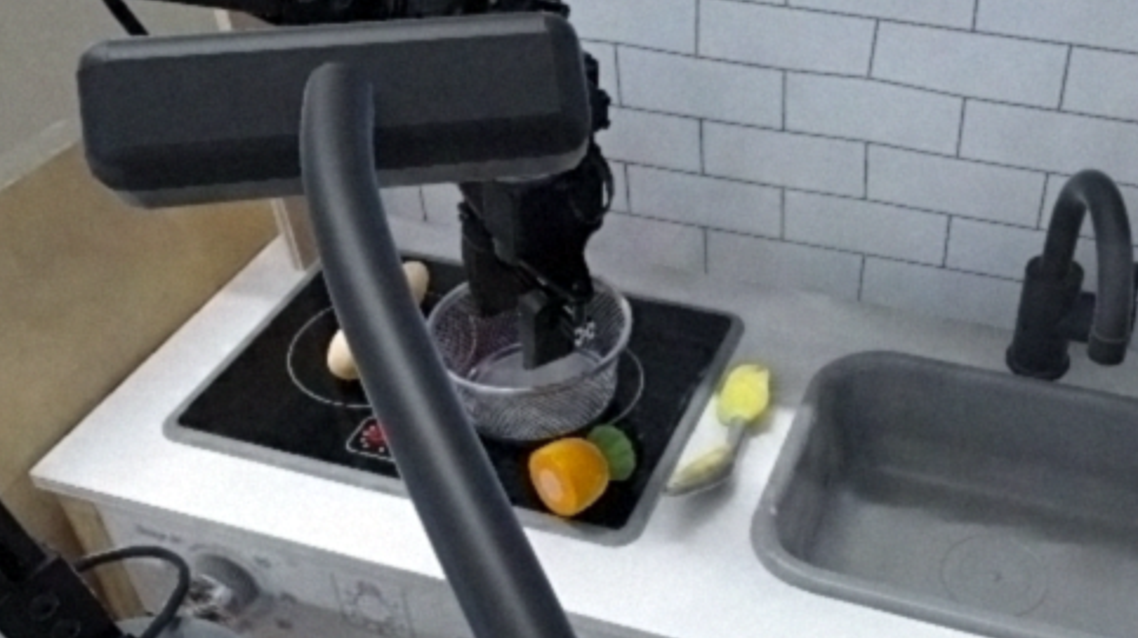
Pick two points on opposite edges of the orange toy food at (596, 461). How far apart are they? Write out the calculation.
True size ≈ 5.3 cm
Edges: (537, 491), (631, 444)
Size in the image = √((631 − 537)² + (491 − 444)²) = 105 px
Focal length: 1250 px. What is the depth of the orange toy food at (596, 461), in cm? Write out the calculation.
Depth = focal length × true size ÷ size in the image = 1250 × 5.3 ÷ 105 = 63.1 cm
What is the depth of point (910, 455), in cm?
74.8
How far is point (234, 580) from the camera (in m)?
0.669
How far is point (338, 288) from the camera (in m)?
0.188
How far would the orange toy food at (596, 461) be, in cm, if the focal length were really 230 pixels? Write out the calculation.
Depth = focal length × true size ÷ size in the image = 230 × 5.3 ÷ 105 = 11.6 cm
